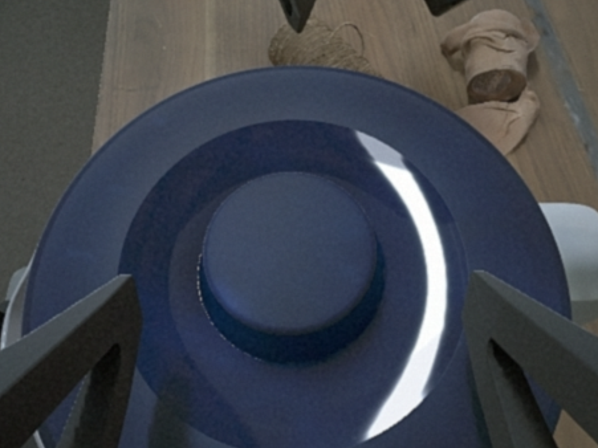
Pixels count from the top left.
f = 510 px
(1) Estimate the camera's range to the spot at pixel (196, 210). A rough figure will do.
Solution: about 0.16 m
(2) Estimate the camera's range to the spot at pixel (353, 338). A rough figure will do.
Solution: about 0.14 m
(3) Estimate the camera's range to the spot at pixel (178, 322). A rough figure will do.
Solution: about 0.14 m
